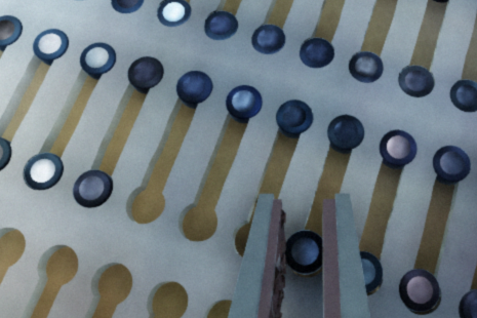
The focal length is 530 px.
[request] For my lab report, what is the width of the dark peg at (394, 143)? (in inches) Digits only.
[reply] 0.4
